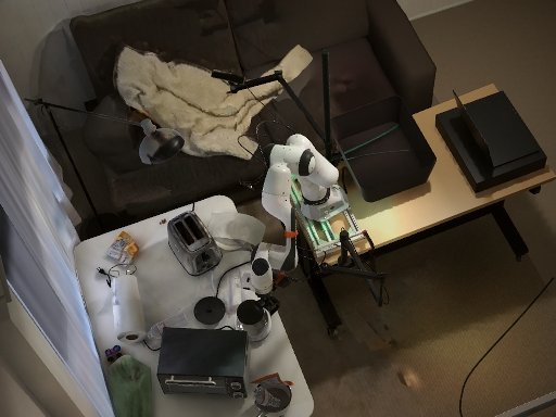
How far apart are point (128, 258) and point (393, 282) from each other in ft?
4.905

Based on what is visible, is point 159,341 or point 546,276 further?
point 546,276

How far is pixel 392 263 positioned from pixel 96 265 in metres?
1.644

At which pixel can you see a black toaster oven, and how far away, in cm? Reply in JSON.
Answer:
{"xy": [188, 363], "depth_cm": 373.5}

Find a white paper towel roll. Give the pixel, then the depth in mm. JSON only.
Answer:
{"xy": [126, 324], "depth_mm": 3939}

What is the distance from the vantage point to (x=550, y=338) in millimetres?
4693

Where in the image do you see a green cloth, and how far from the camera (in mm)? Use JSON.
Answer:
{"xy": [135, 382], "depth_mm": 3888}

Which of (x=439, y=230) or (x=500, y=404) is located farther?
(x=439, y=230)

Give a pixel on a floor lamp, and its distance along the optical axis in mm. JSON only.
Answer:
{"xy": [158, 141], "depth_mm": 3828}

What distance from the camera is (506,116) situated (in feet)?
14.260

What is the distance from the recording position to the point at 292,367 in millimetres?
3914

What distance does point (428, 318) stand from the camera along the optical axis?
4794 mm

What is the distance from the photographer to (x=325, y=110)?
408.3cm

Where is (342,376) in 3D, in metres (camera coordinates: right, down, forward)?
(0.330, 0.856, 4.661)

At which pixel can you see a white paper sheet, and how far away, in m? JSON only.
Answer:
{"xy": [238, 230], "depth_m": 4.256}

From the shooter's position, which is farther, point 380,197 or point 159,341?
point 380,197

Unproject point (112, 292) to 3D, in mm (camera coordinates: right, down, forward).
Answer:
(-734, 373, 4048)

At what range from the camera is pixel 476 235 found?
5032 millimetres

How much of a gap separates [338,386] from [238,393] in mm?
988

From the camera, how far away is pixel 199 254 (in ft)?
13.267

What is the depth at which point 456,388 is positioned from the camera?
4588 millimetres

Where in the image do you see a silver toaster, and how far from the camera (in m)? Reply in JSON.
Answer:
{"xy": [186, 237], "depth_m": 4.183}

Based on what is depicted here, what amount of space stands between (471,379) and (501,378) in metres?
0.146
